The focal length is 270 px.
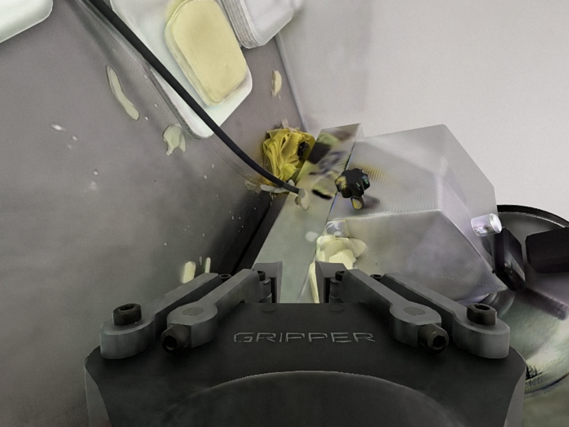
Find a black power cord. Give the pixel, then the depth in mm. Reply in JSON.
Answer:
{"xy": [135, 38], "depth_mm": 227}

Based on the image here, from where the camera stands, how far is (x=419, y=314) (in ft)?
0.199

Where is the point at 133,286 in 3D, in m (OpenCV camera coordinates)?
(-0.143, 0.069, 0.263)

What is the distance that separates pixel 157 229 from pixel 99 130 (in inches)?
4.02

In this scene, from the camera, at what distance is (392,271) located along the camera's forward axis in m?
0.368

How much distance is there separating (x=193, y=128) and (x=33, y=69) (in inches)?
4.95

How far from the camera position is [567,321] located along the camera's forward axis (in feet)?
0.913

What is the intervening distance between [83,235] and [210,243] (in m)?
0.141

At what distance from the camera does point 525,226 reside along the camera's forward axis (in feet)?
1.228

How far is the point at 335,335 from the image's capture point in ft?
0.211

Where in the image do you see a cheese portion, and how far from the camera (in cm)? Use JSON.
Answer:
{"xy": [204, 35], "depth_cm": 30.0}

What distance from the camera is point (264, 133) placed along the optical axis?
444mm

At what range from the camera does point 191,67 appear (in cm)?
29.4

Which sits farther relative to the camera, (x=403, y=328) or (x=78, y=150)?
(x=78, y=150)

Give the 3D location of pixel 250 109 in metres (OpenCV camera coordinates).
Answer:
(-0.050, -0.156, 0.409)

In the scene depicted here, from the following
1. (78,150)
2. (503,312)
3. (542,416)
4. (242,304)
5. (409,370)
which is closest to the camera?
(409,370)

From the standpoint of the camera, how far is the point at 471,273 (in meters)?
0.325

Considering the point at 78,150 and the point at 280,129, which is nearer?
the point at 78,150

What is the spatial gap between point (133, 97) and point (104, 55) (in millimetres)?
36
